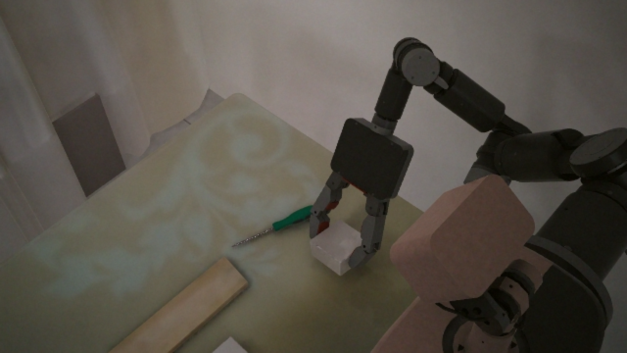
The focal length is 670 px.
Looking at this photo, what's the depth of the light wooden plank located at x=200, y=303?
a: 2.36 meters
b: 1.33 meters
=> b
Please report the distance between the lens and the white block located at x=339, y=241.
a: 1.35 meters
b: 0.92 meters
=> a
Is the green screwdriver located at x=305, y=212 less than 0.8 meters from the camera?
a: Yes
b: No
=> b
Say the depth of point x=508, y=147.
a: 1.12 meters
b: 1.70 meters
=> a
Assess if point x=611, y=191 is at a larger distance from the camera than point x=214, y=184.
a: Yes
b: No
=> b
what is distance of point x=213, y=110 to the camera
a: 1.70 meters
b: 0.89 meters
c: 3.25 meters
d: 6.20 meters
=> a
